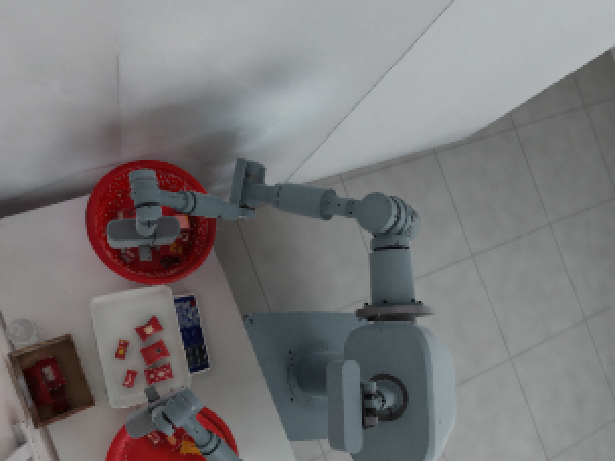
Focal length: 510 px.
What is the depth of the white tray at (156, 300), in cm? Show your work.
True size ≈ 21.7 cm
Opposite edges: (99, 354), (181, 336)
Apparent size = sqrt((181 - 99)^2 + (354 - 336)^2) = 84 px
Distance = focal length * true size / apparent size = 510 * 21.7 / 84 = 131.8 cm
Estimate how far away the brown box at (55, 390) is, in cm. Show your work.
True size ≈ 21.5 cm
Opposite edges: (38, 342), (66, 418)
Apparent size = sqrt((66 - 38)^2 + (418 - 342)^2) = 81 px
Distance = focal length * true size / apparent size = 510 * 21.5 / 81 = 135.4 cm
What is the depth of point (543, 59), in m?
1.86
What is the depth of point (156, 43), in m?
0.90
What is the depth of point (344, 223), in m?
2.57
